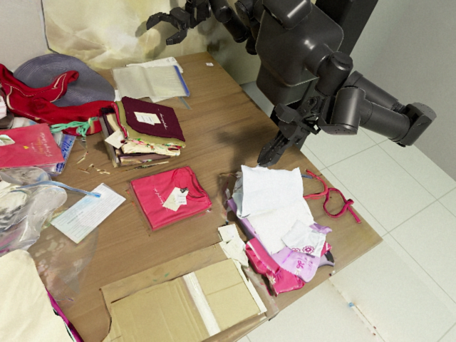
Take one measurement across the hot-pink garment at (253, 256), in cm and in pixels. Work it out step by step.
True span ≈ 23.8 cm
Edges: (233, 238), (290, 290)
Span in pixels = √((290 - 233)² + (290 - 238)²) = 77 px
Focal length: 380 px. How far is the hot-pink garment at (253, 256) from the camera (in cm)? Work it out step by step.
Depth = focal length · true span / span in pixels = 380 · 23.8 / 77 = 117.5 cm
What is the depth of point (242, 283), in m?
1.14
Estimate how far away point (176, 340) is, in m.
0.99
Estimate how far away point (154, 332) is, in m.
0.99
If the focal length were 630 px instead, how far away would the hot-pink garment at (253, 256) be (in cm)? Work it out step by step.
Depth = focal length · true span / span in pixels = 630 · 23.8 / 77 = 194.7 cm
